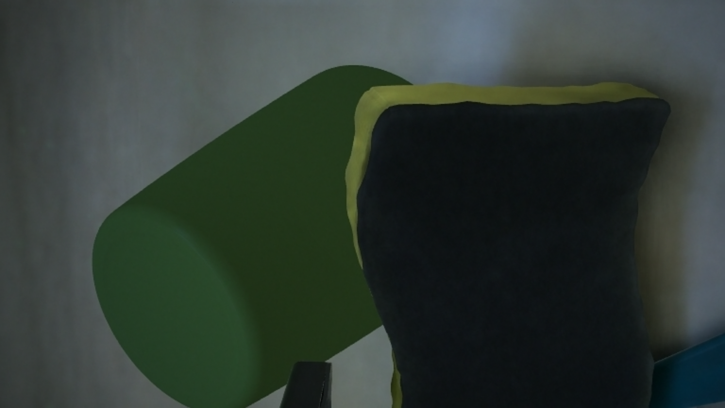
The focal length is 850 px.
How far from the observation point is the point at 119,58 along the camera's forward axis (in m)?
0.326

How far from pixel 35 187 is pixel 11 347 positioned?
0.077 metres

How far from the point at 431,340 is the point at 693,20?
100mm

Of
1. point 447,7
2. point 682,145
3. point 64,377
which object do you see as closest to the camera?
point 682,145

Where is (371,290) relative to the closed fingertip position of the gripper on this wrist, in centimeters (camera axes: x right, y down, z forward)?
(-2.9, -1.8, 4.2)

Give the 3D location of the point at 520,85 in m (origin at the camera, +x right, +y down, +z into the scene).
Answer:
(0.043, -0.032, 0.234)

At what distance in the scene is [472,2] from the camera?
233 millimetres

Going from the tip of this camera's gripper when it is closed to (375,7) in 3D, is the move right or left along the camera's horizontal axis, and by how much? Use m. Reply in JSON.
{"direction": "left", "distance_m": 0.028}

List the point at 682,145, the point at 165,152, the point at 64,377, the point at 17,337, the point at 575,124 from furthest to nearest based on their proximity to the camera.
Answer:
1. the point at 64,377
2. the point at 17,337
3. the point at 165,152
4. the point at 682,145
5. the point at 575,124

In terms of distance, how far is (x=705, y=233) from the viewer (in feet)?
0.719

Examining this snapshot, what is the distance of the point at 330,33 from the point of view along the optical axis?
26.4 cm

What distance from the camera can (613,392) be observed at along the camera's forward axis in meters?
0.229

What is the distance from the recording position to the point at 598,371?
226 mm

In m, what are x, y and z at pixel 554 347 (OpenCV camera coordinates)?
(0.050, 0.037, 0.221)

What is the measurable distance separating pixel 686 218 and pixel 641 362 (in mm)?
40

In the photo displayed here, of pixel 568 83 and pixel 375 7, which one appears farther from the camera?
pixel 375 7

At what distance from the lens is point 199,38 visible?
29.8cm

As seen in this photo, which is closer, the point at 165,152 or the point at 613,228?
the point at 613,228

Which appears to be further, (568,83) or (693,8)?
(568,83)

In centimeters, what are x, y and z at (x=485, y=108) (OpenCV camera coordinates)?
(2.7, -2.1, 18.8)

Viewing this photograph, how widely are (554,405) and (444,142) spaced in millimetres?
85

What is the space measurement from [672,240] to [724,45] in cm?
5.3

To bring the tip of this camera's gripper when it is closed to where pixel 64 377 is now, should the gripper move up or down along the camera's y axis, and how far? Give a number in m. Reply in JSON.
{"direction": "down", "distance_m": 0.043}

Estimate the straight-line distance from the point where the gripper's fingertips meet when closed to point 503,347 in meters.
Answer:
0.053

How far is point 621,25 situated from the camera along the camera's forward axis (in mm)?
212

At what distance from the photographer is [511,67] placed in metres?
0.233

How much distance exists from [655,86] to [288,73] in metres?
0.119
